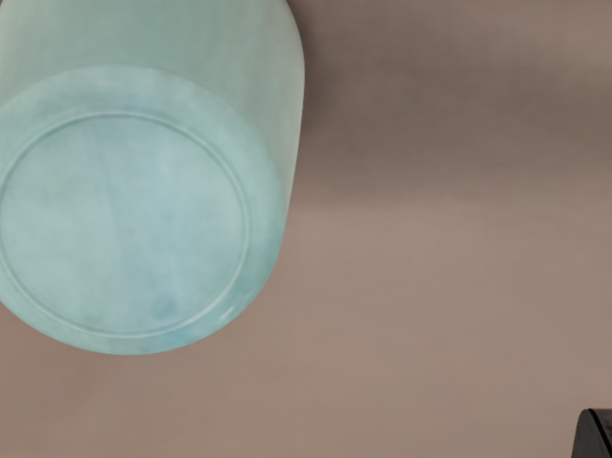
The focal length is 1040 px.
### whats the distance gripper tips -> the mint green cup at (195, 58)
About 73 millimetres.

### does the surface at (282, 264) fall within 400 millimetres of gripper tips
Yes.

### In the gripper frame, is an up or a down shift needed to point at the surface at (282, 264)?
Down.

